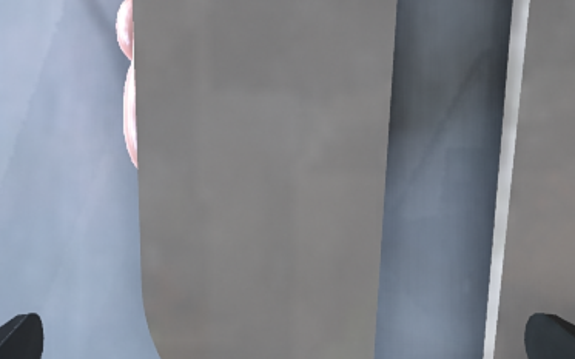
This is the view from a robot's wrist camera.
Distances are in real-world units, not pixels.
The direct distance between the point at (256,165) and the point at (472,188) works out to 52 mm.
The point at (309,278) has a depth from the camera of 104 mm.
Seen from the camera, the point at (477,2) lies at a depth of 121 mm.
